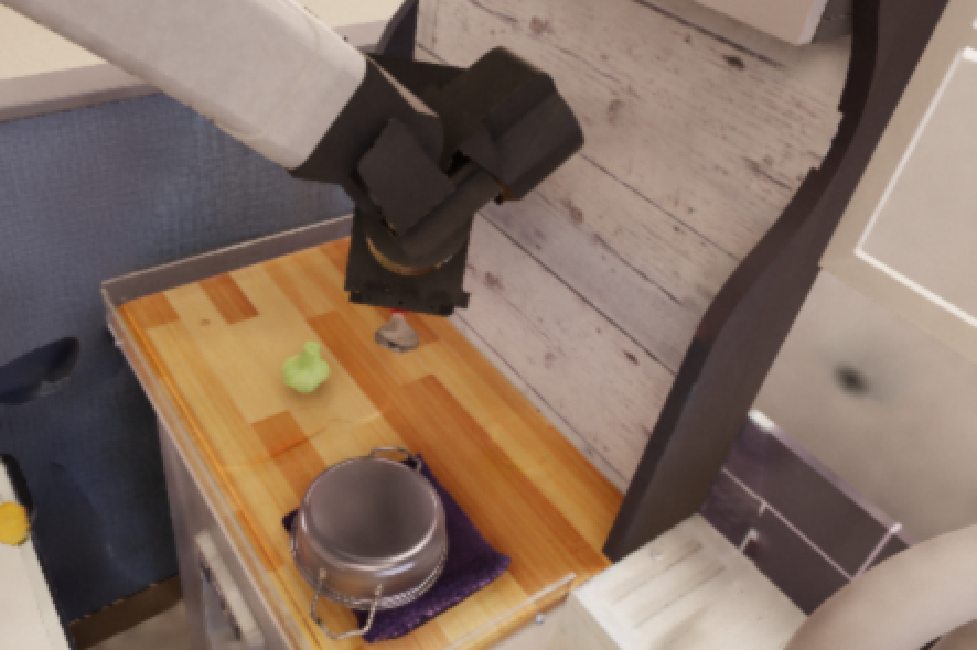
How much is the width of the silver metal pot at (x=367, y=518) (inches)?
3.7 inches

How far is the silver metal pot at (x=367, y=518) from where the picture was taken (inches)?
19.2 inches

Between the green toy vegetable at (x=298, y=375) and the silver metal pot at (x=367, y=518), how far is it (inches)?
6.2 inches

How far does the green toy vegetable at (x=298, y=375) lie from the point of view of this shot (inches)?
24.3 inches

